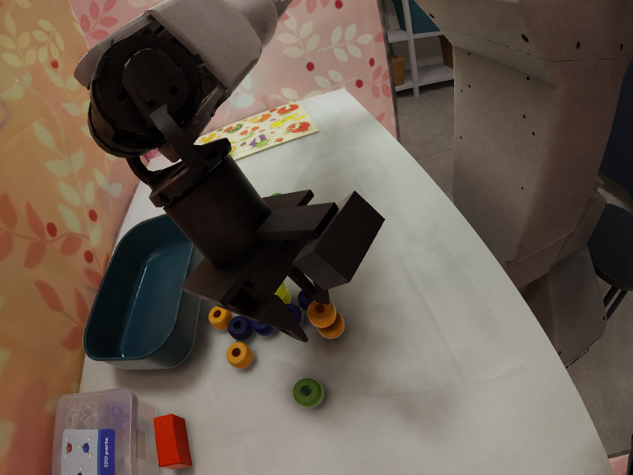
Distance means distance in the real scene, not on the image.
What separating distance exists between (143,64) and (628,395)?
4.689ft

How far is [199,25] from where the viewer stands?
0.175 m

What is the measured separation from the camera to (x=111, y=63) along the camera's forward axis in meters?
0.118

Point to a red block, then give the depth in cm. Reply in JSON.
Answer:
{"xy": [167, 440], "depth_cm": 23.7}

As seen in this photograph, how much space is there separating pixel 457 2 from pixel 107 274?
0.550 metres

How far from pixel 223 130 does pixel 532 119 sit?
720mm

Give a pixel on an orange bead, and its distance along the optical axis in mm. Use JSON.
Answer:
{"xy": [241, 350], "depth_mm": 304}

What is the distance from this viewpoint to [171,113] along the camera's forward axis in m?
0.137

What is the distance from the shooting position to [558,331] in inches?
20.87

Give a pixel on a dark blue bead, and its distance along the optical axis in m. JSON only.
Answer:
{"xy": [238, 326], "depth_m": 0.339}

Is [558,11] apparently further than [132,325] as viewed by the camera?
No

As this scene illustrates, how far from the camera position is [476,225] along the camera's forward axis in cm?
45.7

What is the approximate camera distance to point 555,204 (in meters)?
0.315

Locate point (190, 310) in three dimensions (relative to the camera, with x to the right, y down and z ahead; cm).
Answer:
(-14.9, 8.7, 33.9)

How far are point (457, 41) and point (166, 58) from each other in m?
0.339

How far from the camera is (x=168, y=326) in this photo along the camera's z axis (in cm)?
36.4

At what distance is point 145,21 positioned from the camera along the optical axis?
0.483 feet

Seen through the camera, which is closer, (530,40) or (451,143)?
(530,40)

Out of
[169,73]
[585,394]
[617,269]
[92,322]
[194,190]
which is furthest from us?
[585,394]

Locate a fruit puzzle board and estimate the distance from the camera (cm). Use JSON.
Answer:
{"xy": [242, 152], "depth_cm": 64.1}

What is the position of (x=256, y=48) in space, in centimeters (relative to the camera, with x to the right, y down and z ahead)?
(-5.1, -16.3, 22.8)
